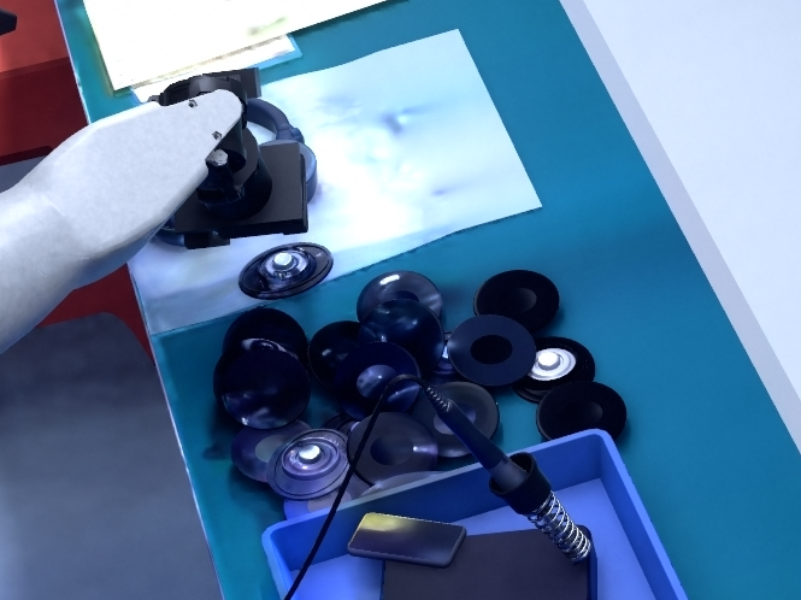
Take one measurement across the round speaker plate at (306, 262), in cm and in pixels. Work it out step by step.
Real size ≈ 8.2 cm
Edges: (238, 286), (332, 255)
Size in pixels = √((332 − 238)² + (286 − 255)²) = 99 px
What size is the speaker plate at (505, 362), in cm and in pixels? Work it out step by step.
Real size ≈ 6.9 cm
Edges: (447, 351), (536, 351)
Size in pixels = 536 − 447 = 89 px
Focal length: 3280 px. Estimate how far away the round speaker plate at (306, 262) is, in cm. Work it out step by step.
Depth = focal length × real size ÷ size in pixels = 3280 × 8.2 ÷ 99 = 271.7 cm
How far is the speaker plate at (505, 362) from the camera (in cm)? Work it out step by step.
Depth = focal length × real size ÷ size in pixels = 3280 × 6.9 ÷ 89 = 254.3 cm
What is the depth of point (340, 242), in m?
2.73
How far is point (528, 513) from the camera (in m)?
2.29
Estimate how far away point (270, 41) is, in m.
2.99
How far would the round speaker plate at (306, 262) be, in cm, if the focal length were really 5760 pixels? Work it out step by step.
Depth = focal length × real size ÷ size in pixels = 5760 × 8.2 ÷ 99 = 477.1 cm
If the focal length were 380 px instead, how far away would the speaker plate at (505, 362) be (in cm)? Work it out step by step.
Depth = focal length × real size ÷ size in pixels = 380 × 6.9 ÷ 89 = 29.5 cm
